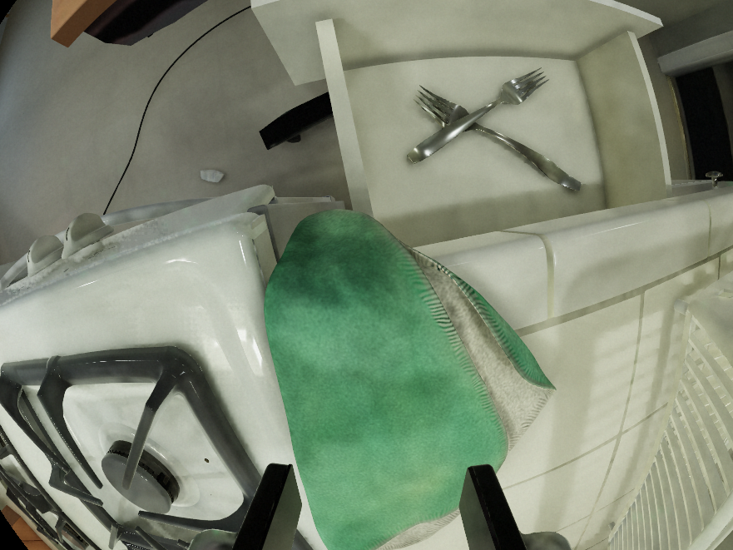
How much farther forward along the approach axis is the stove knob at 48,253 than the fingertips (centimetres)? roughly 9.9 centimetres
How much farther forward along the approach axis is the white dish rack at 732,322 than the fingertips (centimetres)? roughly 0.7 centimetres
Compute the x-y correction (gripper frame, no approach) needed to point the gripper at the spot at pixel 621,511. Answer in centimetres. right 25.1 centimetres; down 20.7 centimetres
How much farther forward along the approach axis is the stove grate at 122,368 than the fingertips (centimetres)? roughly 4.0 centimetres
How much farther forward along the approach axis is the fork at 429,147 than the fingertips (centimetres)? roughly 23.0 centimetres
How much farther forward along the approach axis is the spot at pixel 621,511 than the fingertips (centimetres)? roughly 6.9 centimetres
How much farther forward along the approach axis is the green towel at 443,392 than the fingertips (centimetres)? roughly 4.5 centimetres
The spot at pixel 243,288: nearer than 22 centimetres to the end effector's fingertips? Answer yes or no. yes
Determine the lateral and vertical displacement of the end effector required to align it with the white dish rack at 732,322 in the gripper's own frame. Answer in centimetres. right 16.8 centimetres; up 3.8 centimetres
